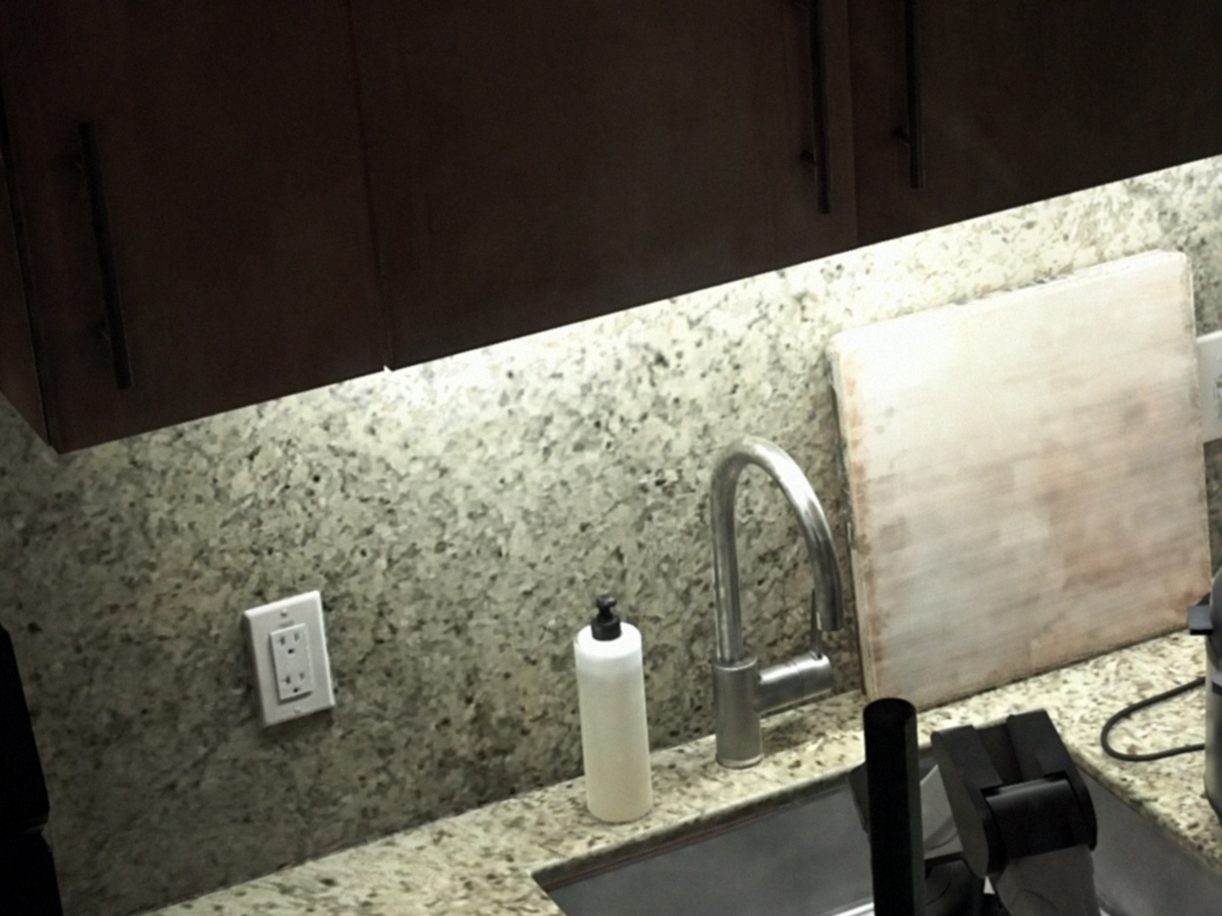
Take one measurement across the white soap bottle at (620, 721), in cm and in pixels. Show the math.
Physical span ≈ 5.8 cm
Opposite edges: (581, 725), (646, 720)
Span in pixels = √((646 - 581)² + (725 - 720)²) = 65 px
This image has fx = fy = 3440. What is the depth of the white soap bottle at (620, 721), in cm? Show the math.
Distance = focal length × physical span / span in pixels = 3440 × 5.8 / 65 = 307.0 cm
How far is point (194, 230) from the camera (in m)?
2.45
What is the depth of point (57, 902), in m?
2.84
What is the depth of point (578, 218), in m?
2.59
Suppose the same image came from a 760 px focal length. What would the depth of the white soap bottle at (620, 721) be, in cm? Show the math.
Distance = focal length × physical span / span in pixels = 760 × 5.8 / 65 = 67.8 cm
